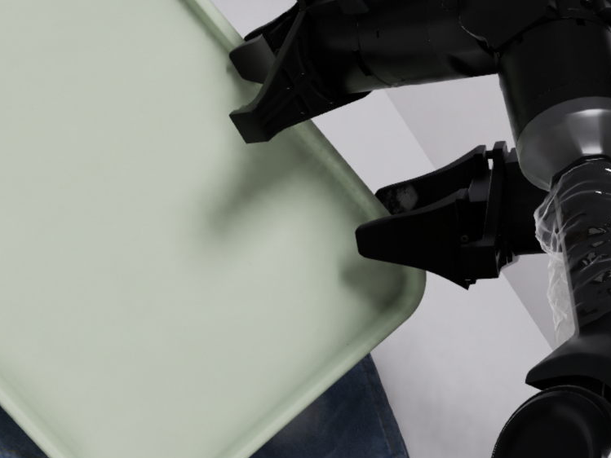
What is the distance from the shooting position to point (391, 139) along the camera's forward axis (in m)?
1.450

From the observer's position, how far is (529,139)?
0.586 m

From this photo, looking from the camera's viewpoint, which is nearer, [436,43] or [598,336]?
[598,336]

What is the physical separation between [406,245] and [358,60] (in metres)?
0.132

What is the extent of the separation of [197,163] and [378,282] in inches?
5.53

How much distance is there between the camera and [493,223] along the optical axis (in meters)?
0.759

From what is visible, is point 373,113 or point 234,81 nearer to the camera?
point 234,81

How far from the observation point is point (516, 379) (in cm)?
137.3

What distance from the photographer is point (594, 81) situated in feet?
1.915

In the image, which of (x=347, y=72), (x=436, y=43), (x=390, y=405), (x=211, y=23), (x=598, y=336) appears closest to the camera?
(x=598, y=336)

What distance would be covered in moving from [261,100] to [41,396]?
0.842 ft

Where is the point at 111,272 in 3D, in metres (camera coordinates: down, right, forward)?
(0.027, -0.122, 0.839)

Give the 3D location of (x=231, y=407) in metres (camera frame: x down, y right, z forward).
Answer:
(0.115, -0.048, 0.858)

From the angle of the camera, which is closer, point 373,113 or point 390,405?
point 390,405

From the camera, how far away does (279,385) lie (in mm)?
861

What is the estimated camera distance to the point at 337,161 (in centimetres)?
83.5

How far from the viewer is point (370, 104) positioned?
4.784ft

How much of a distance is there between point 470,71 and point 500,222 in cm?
12.1

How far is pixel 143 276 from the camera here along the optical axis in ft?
2.761

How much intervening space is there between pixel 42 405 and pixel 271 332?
0.151m

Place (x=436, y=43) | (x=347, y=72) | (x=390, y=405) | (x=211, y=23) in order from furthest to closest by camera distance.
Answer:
1. (x=390, y=405)
2. (x=211, y=23)
3. (x=347, y=72)
4. (x=436, y=43)

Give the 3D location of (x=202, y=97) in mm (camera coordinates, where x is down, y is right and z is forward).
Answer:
(-83, -64, 835)
